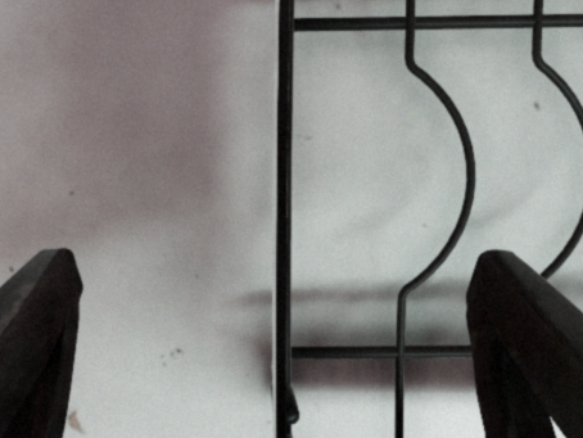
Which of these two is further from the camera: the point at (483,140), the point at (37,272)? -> point at (483,140)
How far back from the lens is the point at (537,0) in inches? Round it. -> 6
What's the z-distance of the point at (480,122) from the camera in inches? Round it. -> 7
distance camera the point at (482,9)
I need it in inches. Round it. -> 7
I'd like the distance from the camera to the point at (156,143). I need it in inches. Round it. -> 7
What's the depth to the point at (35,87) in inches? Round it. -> 7
